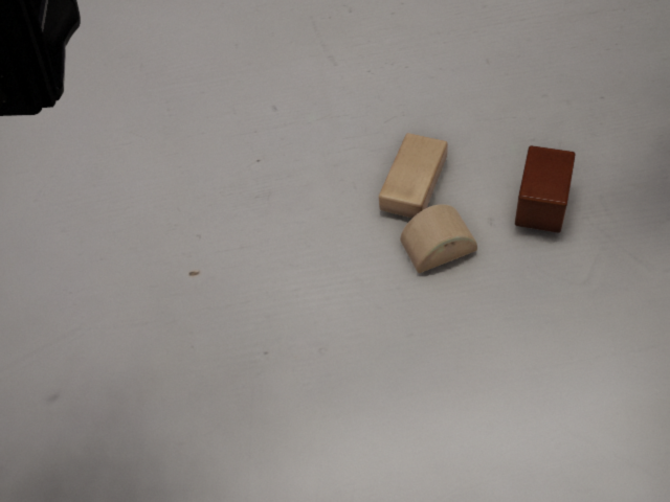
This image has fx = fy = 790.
For the spot at pixel column 392, row 49 and the brown wood block at column 543, row 166, how much farther from the camera is the first (metres)? Digits only.
0.124

How far into the scene is the spot at pixel column 155, row 58, counting from the camera (metres)? Digits only.
0.663

Which is the more distant of the spot at pixel column 306, row 99 and the spot at pixel column 523, row 332?
spot at pixel column 306, row 99

Which one's further back, the spot at pixel column 613, row 161 or the spot at pixel column 535, row 392?
spot at pixel column 613, row 161

